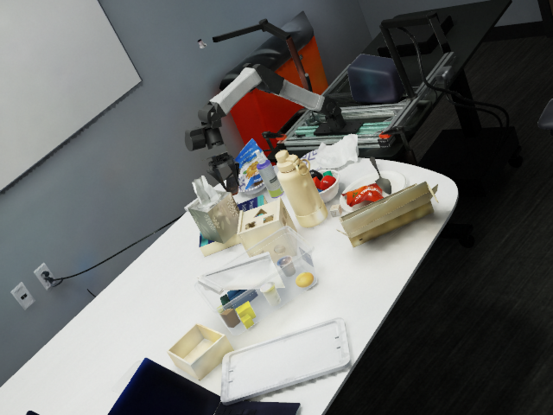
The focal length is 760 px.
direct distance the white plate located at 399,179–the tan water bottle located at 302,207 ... 0.33 meters
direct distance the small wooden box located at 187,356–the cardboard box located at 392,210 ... 0.70 meters
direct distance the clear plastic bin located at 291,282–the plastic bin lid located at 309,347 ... 0.24 meters
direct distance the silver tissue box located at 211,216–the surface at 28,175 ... 1.51 meters
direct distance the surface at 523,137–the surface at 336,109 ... 1.48 meters
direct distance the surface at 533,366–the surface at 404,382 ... 0.46 meters
